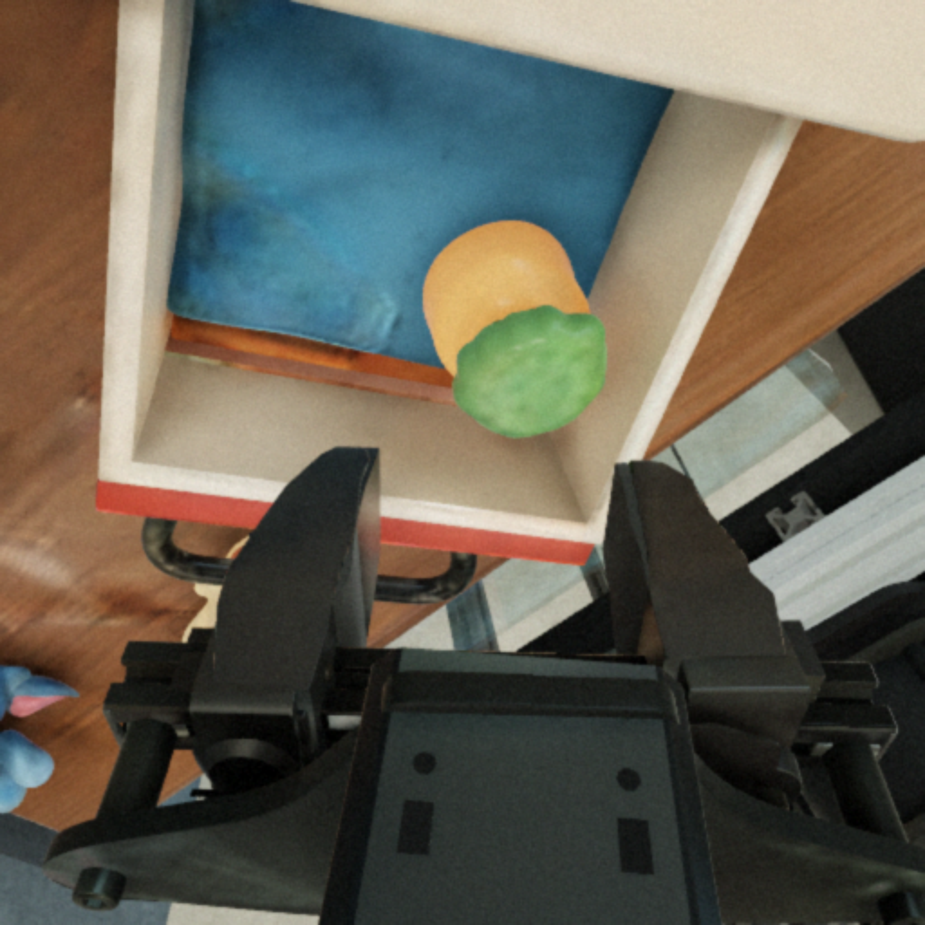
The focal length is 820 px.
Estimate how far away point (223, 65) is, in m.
0.15
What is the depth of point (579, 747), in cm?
6.6
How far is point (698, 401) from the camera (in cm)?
27.9
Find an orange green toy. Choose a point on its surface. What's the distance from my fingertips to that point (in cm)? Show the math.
Where the fingertips would meet: pixel (492, 512), depth ≈ 14.5 cm
Orange green toy: pixel (488, 344), depth ≈ 16.3 cm
Ahead = object depth − fingertip depth = 16.3 − 14.5 = 1.8 cm
Right of the fingertips ≈ 0.0 cm
Down from the fingertips ≈ -3.2 cm
Distance = √(ahead² + right² + down²) = √(1.8² + 0.0² + (-3.2)²) = 3.7 cm
